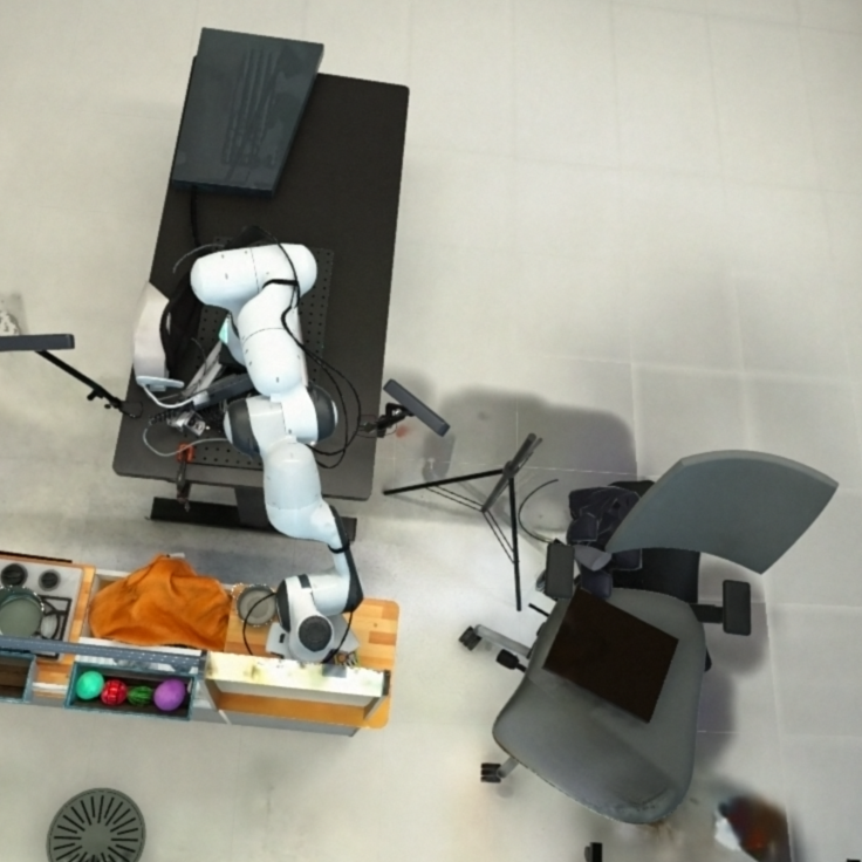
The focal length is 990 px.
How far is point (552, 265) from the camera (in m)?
3.475
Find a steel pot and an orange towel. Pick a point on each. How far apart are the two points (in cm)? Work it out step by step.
Steel pot: pixel (19, 614), depth ≈ 222.0 cm
Orange towel: pixel (122, 614), depth ≈ 232.0 cm
Offset in the image plane ≈ 20.0 cm
Depth offset = 232.0 - 222.0 = 10.0 cm
Distance = √(offset in the image plane² + depth offset²) = √(20.0² + 10.0²) = 22.4 cm
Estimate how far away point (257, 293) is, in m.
2.022
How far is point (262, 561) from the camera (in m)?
2.954
